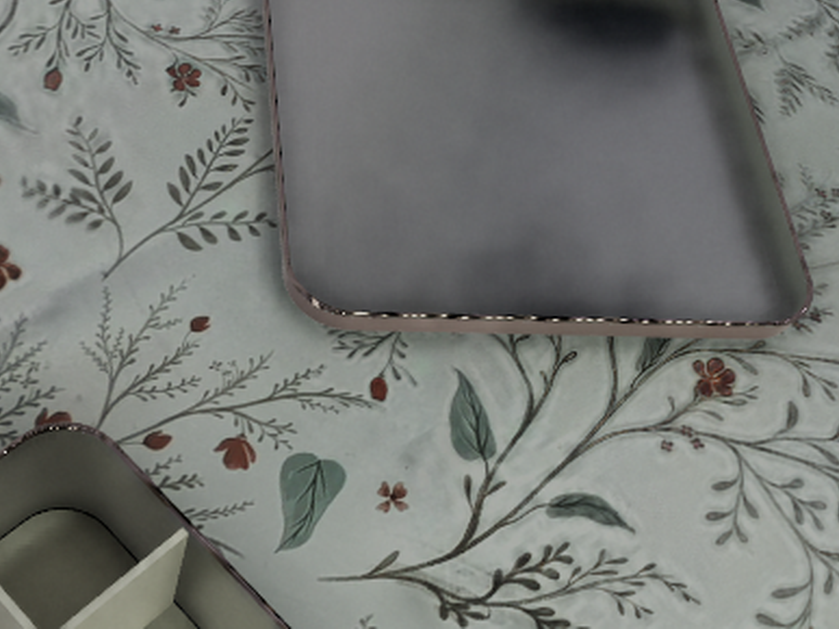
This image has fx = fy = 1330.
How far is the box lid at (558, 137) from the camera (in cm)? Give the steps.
True size ≈ 19.0 cm
Opposite edges: (273, 137), (762, 137)
Size in the image = 762 - 273 = 489 px
Distance from the camera = focal length · true size / size in the image = 1330 · 19.0 / 489 = 51.7 cm
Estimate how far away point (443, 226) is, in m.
0.47
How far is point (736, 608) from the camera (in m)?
0.41
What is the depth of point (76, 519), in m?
0.39
